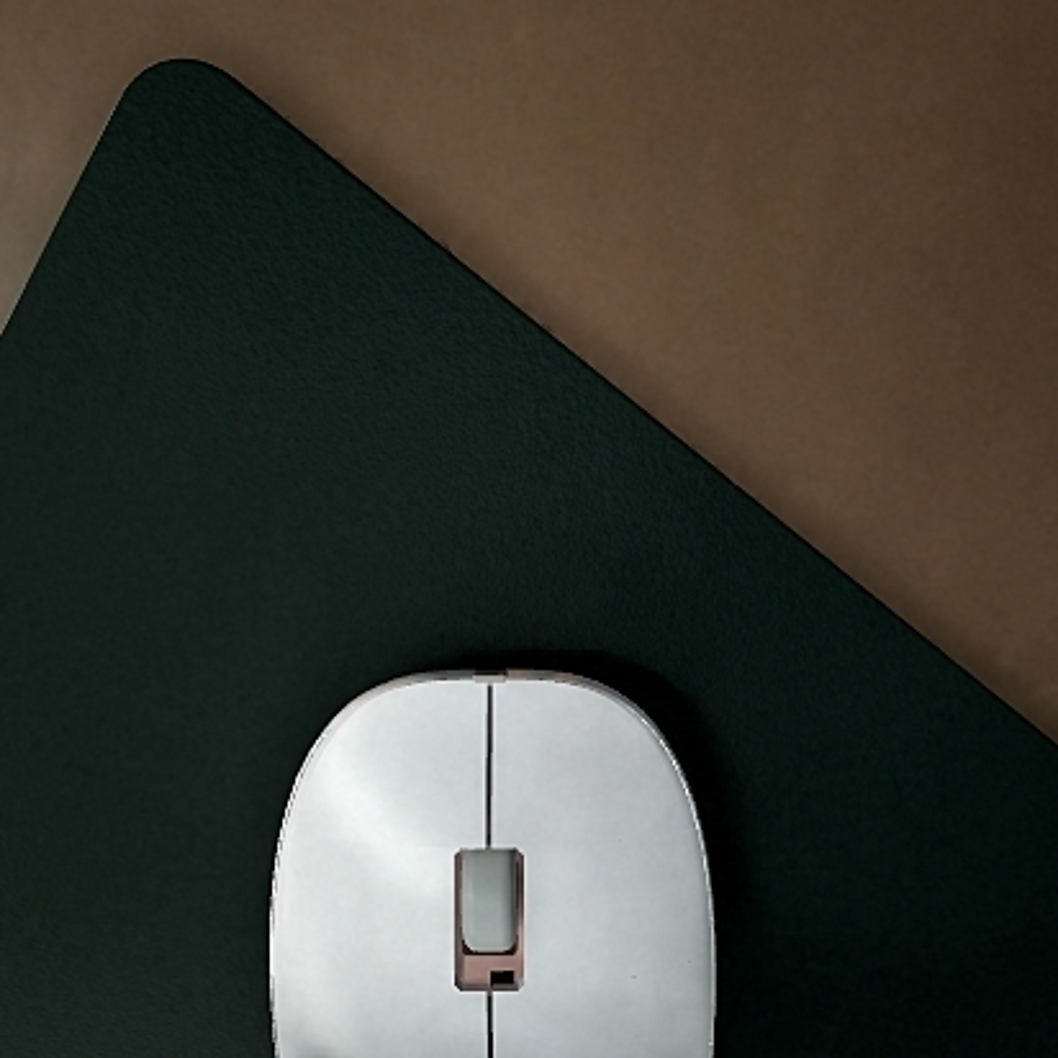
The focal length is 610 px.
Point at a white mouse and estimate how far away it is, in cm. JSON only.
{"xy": [414, 923], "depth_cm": 7.6}
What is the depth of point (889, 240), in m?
0.080
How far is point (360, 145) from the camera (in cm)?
7.7
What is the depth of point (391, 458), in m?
0.083
